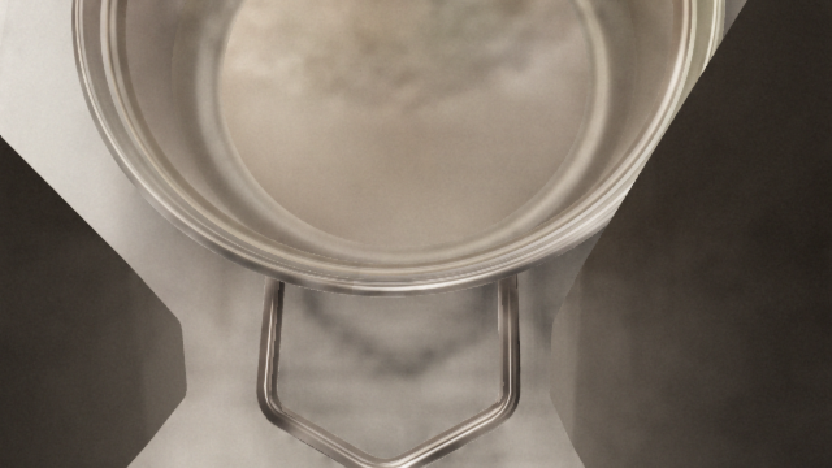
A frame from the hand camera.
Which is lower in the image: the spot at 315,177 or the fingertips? the fingertips
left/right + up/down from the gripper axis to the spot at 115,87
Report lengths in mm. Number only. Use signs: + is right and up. -39, 39
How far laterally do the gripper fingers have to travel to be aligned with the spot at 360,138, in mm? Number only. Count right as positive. -4
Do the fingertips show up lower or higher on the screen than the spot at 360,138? lower
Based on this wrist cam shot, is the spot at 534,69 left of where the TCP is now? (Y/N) N
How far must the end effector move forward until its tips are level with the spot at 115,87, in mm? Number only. 12
